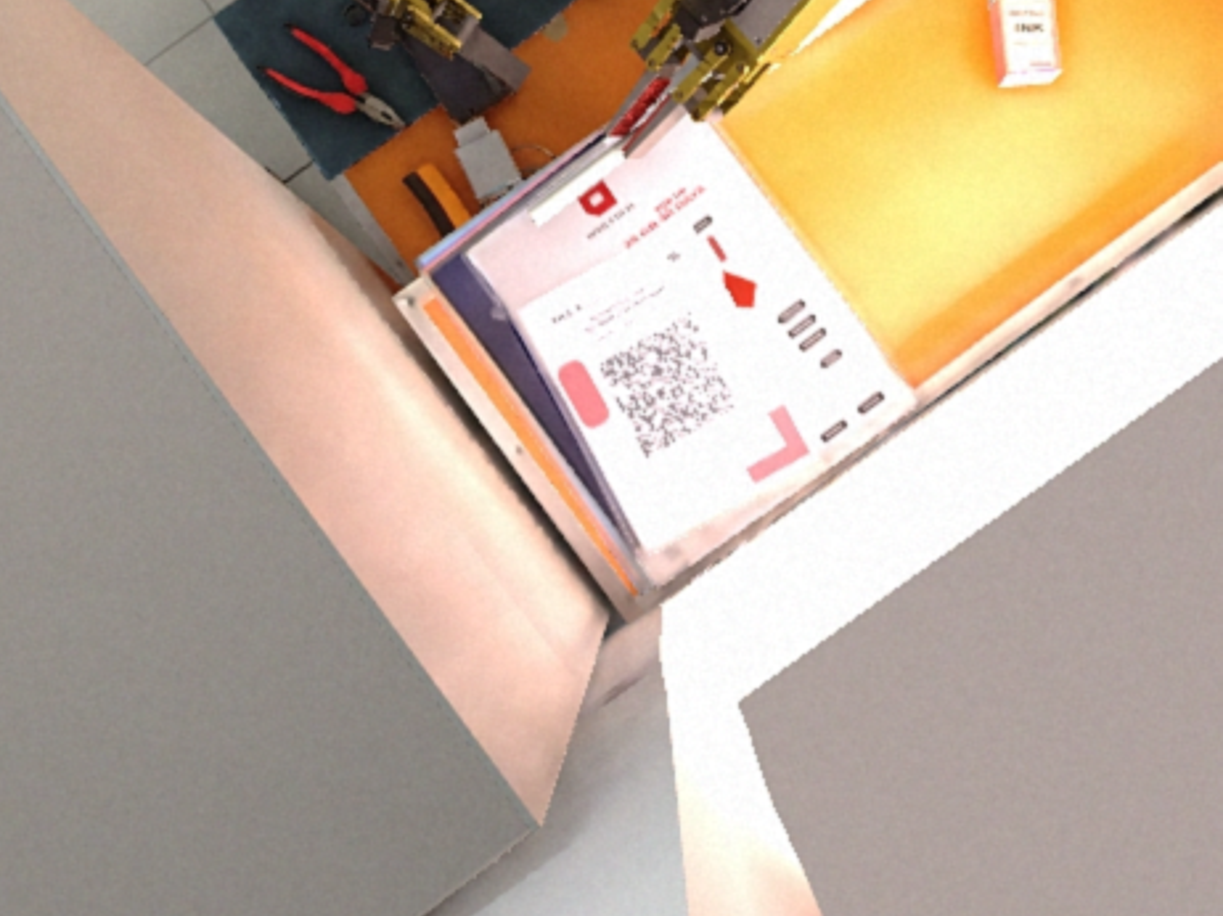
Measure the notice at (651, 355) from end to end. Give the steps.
Actual size ≈ 20.7 cm
Opposite edges: (603, 265), (734, 507)
Apparent size = √((734 − 603)² + (507 − 265)²) = 275 px
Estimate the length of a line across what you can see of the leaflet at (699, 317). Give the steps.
Actual size ≈ 22.4 cm
Opposite edges: (561, 415), (804, 244)
Apparent size = √((804 − 561)² + (415 − 244)²) = 297 px
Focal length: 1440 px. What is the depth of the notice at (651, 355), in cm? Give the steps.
Depth = focal length × actual size ÷ apparent size = 1440 × 20.7 ÷ 275 = 108.4 cm
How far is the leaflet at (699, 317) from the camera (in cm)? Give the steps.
Depth = focal length × actual size ÷ apparent size = 1440 × 22.4 ÷ 297 = 108.6 cm
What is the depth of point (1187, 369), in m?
1.021
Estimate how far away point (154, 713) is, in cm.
41.1
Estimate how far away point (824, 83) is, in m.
1.099
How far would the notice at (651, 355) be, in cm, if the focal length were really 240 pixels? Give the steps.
Depth = focal length × actual size ÷ apparent size = 240 × 20.7 ÷ 275 = 18.1 cm
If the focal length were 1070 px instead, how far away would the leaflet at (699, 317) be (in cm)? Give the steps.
Depth = focal length × actual size ÷ apparent size = 1070 × 22.4 ÷ 297 = 80.7 cm
